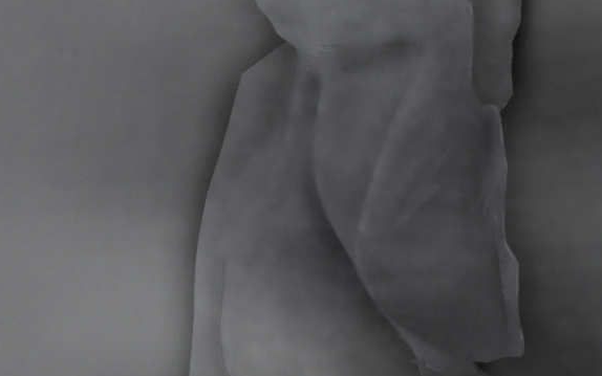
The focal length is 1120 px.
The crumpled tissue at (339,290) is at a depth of 11.4 cm.
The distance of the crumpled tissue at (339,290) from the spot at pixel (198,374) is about 2.3 cm.
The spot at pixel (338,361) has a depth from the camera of 11.3 cm.
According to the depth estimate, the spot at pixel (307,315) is 11.5 cm from the camera.
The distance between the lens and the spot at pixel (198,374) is 12.7 cm.
